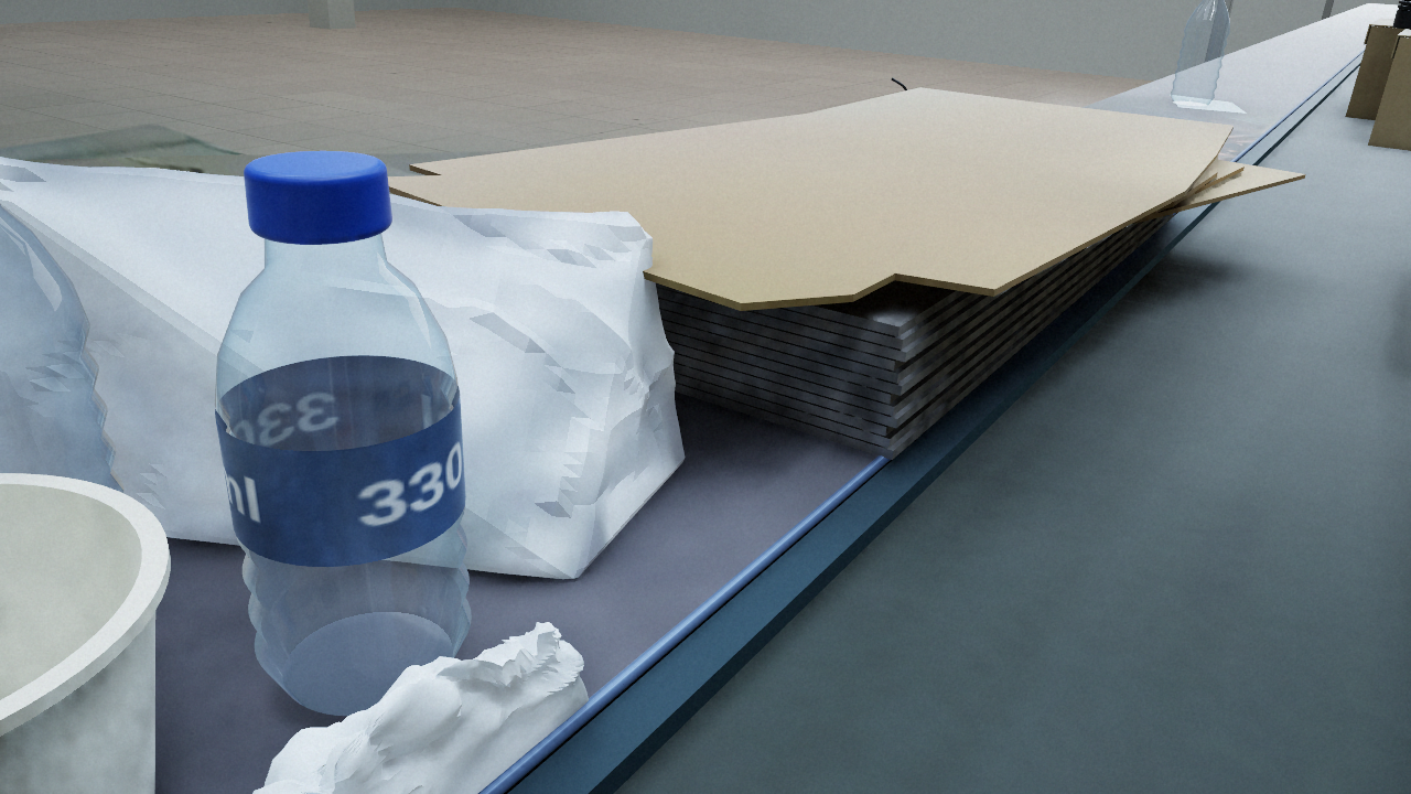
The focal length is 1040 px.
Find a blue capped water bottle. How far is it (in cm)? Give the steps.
Location: (361, 340)
Edge pixels: (220, 449), (460, 410)
Span in the image = sqrt((460 - 220)^2 + (449 - 410)^2) = 243 px
Physical span ≈ 5.4 cm
Depth = focal length * physical span / span in the image = 1040 * 5.4 / 243 = 23.1 cm
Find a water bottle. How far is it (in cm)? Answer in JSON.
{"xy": [1202, 75], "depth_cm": 142.0}
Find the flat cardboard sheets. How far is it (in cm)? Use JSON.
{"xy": [1008, 172], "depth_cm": 58.1}
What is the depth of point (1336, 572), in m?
0.374
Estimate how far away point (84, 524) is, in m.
0.243
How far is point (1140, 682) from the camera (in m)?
0.313
